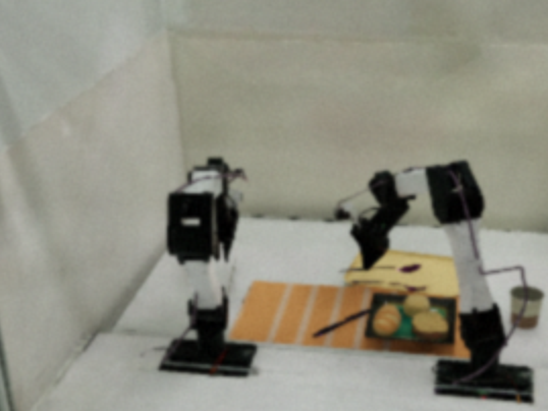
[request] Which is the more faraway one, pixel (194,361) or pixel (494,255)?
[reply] Pixel (494,255)
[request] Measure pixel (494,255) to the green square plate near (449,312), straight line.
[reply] 0.4 metres
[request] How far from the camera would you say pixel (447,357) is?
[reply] 1.9 metres
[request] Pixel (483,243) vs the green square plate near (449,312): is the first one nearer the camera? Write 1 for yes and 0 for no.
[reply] 0
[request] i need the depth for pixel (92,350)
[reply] 2.0 metres
